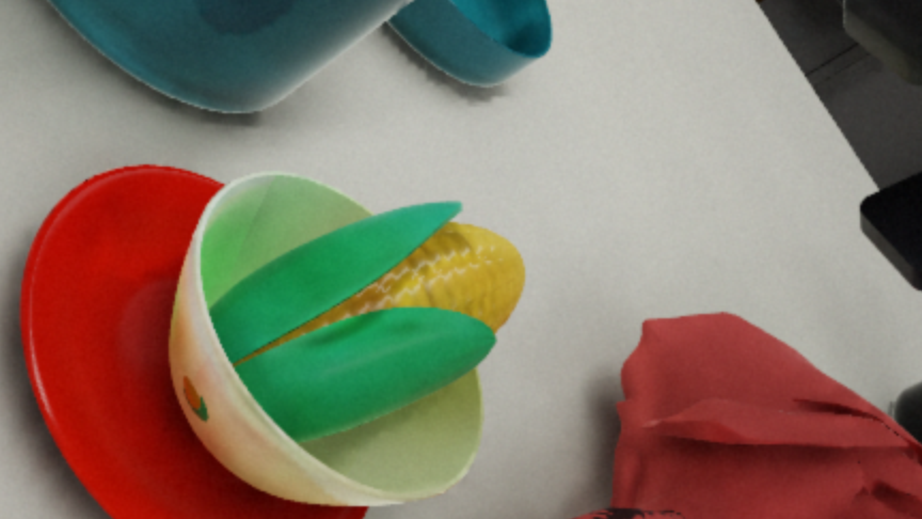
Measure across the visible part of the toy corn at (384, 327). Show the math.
Actual size ≈ 4.0 cm
Opposite edges: (336, 230), (420, 398)
Size in pixels = √((420 − 336)² + (398 − 230)²) = 188 px
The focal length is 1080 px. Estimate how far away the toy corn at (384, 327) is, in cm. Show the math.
Distance = focal length × actual size ÷ size in pixels = 1080 × 4.0 ÷ 188 = 23.0 cm
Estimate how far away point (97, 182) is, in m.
0.240
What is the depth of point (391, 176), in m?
0.362
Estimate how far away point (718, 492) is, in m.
0.327
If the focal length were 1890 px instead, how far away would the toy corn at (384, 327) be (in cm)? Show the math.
Distance = focal length × actual size ÷ size in pixels = 1890 × 4.0 ÷ 188 = 40.2 cm
